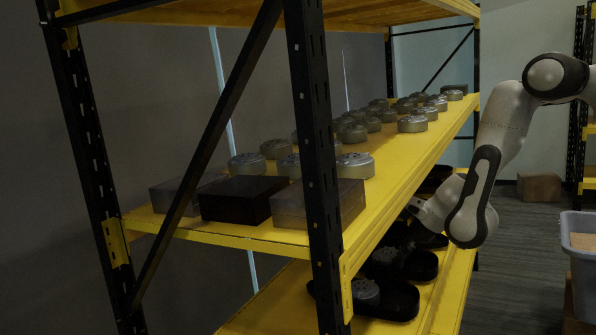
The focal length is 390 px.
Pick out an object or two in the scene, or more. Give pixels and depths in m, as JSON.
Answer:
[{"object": "grey metal cylinder", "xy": [356, 132], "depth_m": 1.161}, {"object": "plain black box", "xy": [242, 204], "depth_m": 0.635}]

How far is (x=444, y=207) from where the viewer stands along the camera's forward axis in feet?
3.501

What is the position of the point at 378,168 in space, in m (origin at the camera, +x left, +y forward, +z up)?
(-0.181, 0.887, -0.003)

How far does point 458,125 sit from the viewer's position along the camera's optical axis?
140.3 cm

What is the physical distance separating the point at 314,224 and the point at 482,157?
564 millimetres

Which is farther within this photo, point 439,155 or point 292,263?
point 292,263

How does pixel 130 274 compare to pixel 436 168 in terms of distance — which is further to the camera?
pixel 436 168

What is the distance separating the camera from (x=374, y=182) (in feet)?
2.603

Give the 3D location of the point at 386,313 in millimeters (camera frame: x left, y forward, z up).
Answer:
(-220, 976, -363)

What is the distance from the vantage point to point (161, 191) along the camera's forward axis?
2.383ft

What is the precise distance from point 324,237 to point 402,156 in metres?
0.561

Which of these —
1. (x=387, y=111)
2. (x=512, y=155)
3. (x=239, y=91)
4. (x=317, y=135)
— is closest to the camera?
(x=317, y=135)

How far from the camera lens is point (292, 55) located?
16.60 inches

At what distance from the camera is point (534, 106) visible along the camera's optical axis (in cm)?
93.0

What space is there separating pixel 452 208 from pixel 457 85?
47.20 inches

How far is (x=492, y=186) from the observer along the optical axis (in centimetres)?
94.1

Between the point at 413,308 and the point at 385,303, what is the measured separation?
0.104 metres

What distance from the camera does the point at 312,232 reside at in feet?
1.552
